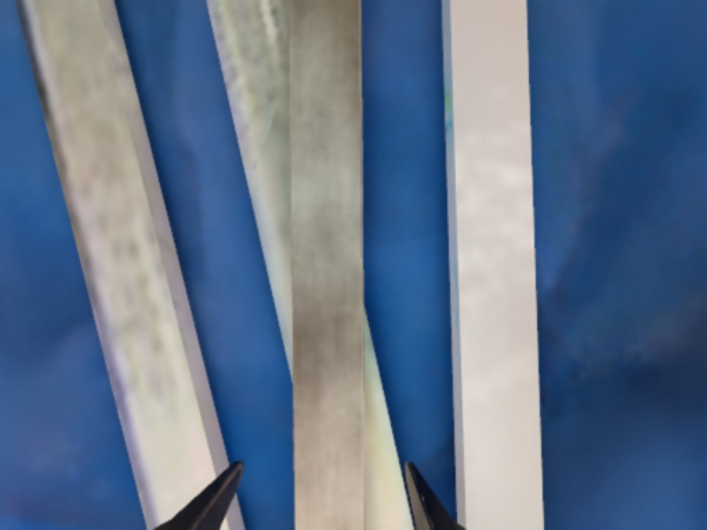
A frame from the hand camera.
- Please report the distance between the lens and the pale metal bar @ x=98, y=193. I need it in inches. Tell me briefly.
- Looks like 5 inches.
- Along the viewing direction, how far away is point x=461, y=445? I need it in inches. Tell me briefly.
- Roughly 5 inches from the viewpoint.
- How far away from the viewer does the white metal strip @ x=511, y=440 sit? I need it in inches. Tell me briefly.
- About 5 inches from the camera.
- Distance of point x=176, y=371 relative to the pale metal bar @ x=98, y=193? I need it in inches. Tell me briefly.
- My estimate is 4 inches.
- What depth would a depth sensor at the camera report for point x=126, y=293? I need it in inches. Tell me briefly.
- I'd estimate 5 inches.
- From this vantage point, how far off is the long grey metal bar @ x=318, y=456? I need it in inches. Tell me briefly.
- About 5 inches.
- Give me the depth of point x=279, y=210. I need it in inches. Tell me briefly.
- Looks like 5 inches.
